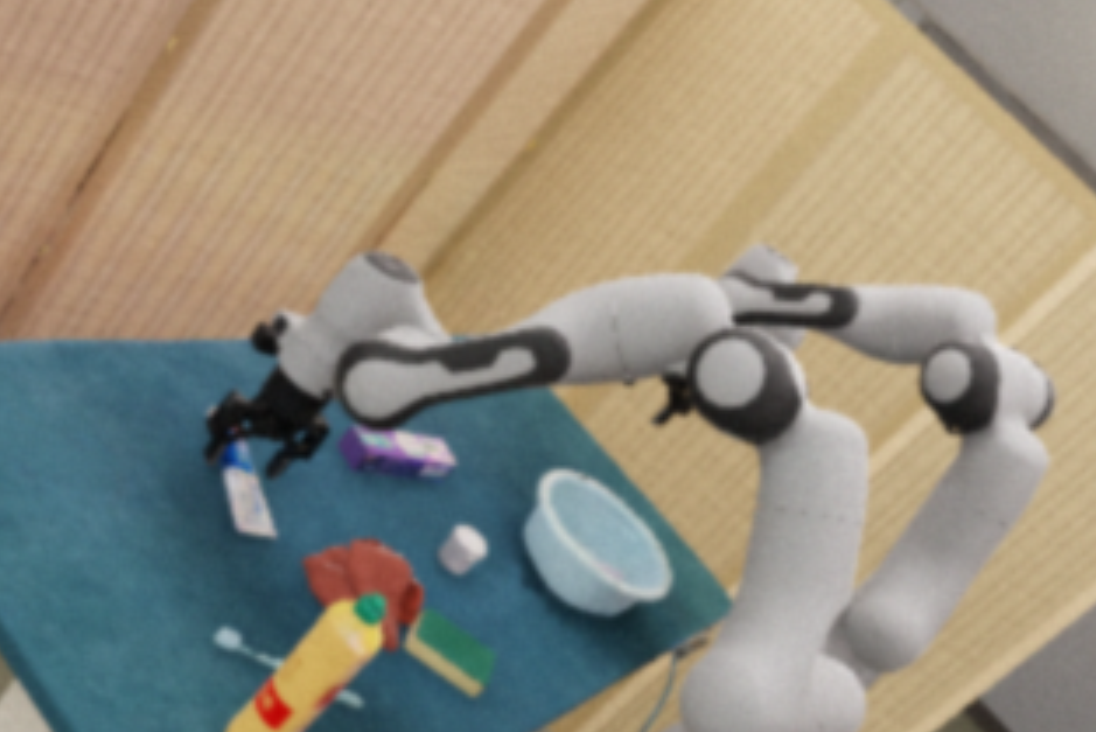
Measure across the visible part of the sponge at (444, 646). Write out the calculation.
True size ≈ 12.1 cm
Edges: (411, 623), (489, 679)
Size in pixels = √((489 - 411)² + (679 - 623)²) = 96 px
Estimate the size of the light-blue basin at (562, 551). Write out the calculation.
True size ≈ 21.8 cm
Edges: (539, 497), (644, 602)
Size in pixels = √((644 - 539)² + (602 - 497)²) = 148 px
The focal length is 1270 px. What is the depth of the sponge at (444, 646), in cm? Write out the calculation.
Distance = focal length × true size / size in pixels = 1270 × 12.1 / 96 = 160.1 cm
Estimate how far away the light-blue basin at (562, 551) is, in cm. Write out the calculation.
Distance = focal length × true size / size in pixels = 1270 × 21.8 / 148 = 187.1 cm
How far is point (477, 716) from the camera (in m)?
1.560
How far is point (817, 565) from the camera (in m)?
1.238
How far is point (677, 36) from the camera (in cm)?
261.4
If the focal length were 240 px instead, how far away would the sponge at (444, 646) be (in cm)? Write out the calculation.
Distance = focal length × true size / size in pixels = 240 × 12.1 / 96 = 30.2 cm
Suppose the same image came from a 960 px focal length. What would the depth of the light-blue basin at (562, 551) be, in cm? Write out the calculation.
Distance = focal length × true size / size in pixels = 960 × 21.8 / 148 = 141.4 cm
